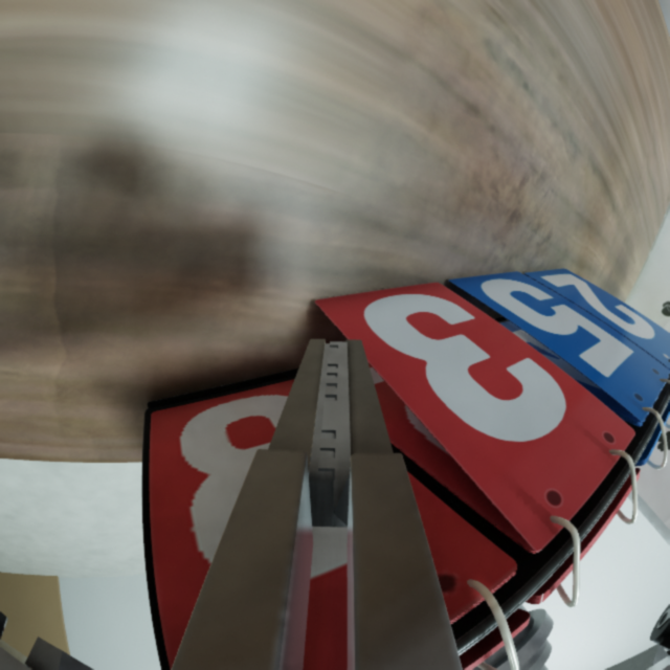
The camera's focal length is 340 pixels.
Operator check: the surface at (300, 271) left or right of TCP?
Measured against the claw, the surface at (300, 271) lies left.
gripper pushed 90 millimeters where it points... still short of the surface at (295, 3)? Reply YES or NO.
NO
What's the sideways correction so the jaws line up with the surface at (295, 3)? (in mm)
In the left-right direction, the surface at (295, 3) is displaced from the claw by 15 millimeters to the left.
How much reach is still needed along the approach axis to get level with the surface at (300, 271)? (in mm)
The forward distance from the fingertips along the gripper's axis to the surface at (300, 271) is 79 millimeters.
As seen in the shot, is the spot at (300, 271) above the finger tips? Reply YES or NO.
YES.
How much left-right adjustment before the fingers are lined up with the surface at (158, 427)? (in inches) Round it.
Compared with the fingertips, the surface at (158, 427) sits off to the side by 3 inches to the left.
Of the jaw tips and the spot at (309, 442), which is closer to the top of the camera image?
The jaw tips are nearer the top of the camera image than the spot at (309, 442).
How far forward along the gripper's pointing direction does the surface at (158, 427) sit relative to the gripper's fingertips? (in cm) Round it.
Along the gripper's pointing direction, the surface at (158, 427) lies ahead of the fingertips by 3 centimeters.
